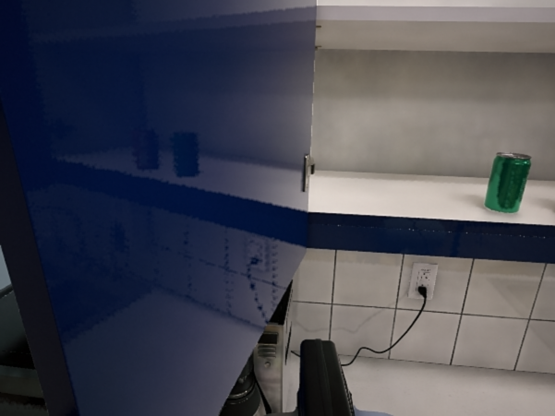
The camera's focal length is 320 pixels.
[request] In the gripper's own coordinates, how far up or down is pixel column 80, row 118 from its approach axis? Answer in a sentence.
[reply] Move the gripper 83 mm up.
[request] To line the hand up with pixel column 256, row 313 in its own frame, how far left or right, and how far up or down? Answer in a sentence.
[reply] You'd move 51 mm left and 95 mm down.
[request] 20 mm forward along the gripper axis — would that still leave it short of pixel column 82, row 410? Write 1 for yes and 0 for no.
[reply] 1
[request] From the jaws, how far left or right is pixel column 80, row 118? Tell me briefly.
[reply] 93 mm left to line up with pixel column 80, row 118.
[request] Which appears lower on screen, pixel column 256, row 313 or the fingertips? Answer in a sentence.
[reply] The fingertips are lower in the photo.
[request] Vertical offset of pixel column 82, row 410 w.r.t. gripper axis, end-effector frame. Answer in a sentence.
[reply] You need 46 mm down.
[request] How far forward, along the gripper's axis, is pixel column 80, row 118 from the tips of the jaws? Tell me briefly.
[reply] 34 mm ahead.
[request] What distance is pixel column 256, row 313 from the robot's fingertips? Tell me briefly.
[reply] Roughly 270 mm.
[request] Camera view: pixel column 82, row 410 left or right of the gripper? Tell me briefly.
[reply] Looks like left.
